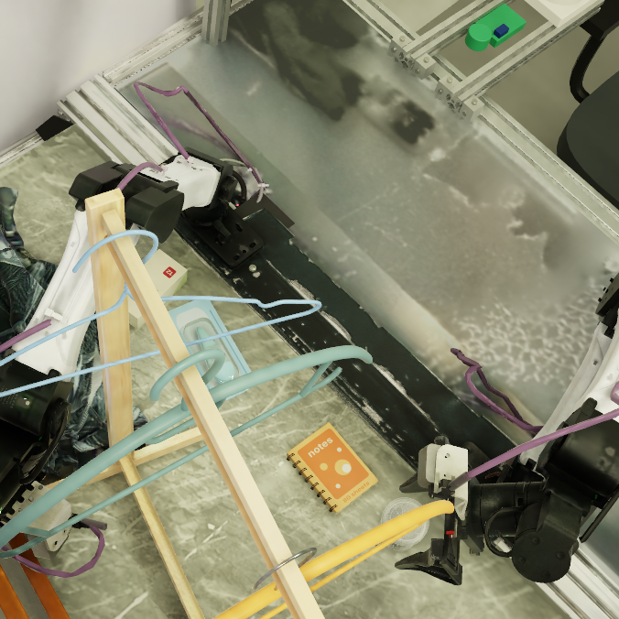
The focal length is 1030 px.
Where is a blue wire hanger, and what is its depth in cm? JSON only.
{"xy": [91, 369], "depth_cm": 95.7}
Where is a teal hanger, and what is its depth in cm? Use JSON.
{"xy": [168, 420], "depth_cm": 80.3}
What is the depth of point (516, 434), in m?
1.428
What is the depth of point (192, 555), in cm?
127.9
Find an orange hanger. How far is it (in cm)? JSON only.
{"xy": [404, 523], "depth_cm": 83.2}
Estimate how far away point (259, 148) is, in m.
1.591
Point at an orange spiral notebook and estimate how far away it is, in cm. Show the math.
Pixel: (333, 471)
Endpoints: (306, 438), (356, 498)
Size in pixels = sqrt((356 - 306)^2 + (498 - 438)^2) = 78 px
Physical size ≈ 10.3 cm
Distance from the camera = focal length * physical size / size in pixels = 1030 * 10.3 / 78 = 136.0 cm
